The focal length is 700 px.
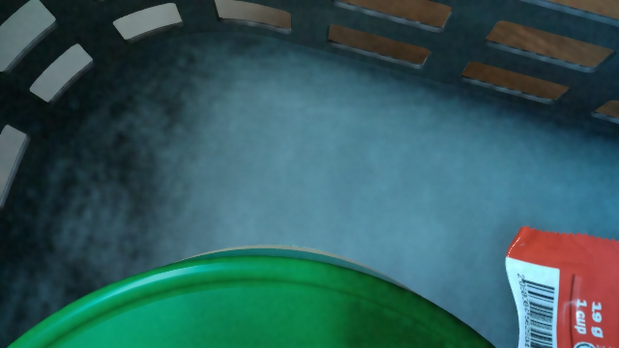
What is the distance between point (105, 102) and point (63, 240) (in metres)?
0.040

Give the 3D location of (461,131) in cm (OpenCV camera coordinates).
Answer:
(4.3, -1.2, 19.8)

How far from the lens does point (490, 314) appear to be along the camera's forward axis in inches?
7.59

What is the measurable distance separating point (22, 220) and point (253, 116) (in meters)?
0.068

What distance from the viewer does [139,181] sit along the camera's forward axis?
196 mm

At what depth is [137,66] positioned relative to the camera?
0.192 metres

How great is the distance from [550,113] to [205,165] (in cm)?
9.5

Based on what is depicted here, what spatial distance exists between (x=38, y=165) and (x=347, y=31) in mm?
105

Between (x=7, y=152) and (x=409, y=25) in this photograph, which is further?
(x=7, y=152)

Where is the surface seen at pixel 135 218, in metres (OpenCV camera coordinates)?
(-0.049, 0.013, 0.195)

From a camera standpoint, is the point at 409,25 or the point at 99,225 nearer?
the point at 409,25

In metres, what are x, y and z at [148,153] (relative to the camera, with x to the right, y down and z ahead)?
(-0.046, -0.006, 0.198)

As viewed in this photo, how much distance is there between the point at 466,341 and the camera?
0.198 feet

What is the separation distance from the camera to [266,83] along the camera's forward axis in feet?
0.654

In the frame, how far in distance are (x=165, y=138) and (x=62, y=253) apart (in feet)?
0.140

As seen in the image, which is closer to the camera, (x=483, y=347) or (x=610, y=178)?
(x=483, y=347)

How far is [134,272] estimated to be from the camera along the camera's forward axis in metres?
0.193

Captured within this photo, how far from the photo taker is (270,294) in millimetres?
61

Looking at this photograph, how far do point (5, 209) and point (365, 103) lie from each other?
0.100 meters

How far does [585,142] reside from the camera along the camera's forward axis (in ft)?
0.633

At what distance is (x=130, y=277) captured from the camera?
61 millimetres

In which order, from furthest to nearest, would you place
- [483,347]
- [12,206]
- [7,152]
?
1. [7,152]
2. [12,206]
3. [483,347]

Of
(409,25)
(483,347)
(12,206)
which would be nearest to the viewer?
(483,347)
